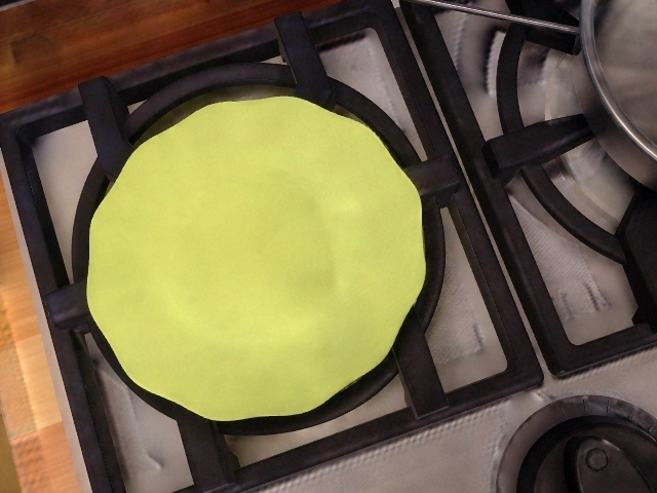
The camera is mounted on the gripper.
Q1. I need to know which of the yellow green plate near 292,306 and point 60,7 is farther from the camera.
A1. point 60,7

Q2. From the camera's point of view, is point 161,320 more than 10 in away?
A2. Nope.

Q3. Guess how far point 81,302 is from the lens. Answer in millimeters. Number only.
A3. 222

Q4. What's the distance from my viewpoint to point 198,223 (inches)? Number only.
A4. 8.9

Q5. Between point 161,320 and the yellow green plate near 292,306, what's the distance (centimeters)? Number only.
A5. 3.7

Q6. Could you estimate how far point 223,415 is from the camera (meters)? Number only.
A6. 0.205

